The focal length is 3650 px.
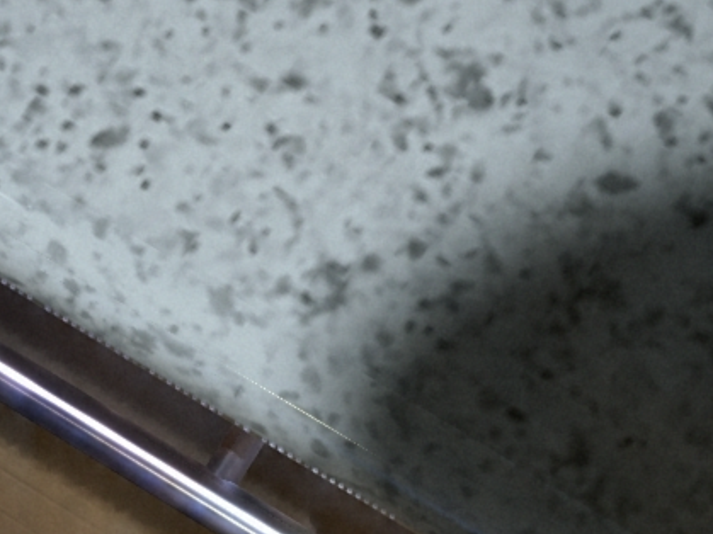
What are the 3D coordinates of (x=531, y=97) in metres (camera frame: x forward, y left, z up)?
(0.800, -0.038, 0.037)

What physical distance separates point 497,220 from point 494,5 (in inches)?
2.09

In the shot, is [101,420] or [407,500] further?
[101,420]

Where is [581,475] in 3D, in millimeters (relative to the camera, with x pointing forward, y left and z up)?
(762, -47, -44)

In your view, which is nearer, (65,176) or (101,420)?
(65,176)

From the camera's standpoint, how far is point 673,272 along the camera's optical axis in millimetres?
784

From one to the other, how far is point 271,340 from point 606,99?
0.311 ft

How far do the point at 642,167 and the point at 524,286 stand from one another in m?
0.039

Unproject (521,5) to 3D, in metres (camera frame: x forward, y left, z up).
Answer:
(0.810, -0.037, 0.058)

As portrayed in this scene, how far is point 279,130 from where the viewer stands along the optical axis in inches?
31.19

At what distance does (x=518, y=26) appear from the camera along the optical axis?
2.649 ft

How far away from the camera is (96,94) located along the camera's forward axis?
79.3cm

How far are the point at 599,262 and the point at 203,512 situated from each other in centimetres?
11.9

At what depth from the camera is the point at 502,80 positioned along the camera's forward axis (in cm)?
80.1

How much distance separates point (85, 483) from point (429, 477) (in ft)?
0.736

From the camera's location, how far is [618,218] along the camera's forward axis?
789 millimetres

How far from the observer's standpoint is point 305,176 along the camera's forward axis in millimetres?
788

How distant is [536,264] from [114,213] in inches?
3.59

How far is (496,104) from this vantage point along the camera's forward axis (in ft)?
2.620

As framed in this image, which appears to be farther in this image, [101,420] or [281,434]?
[101,420]

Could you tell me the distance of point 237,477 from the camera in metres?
0.845
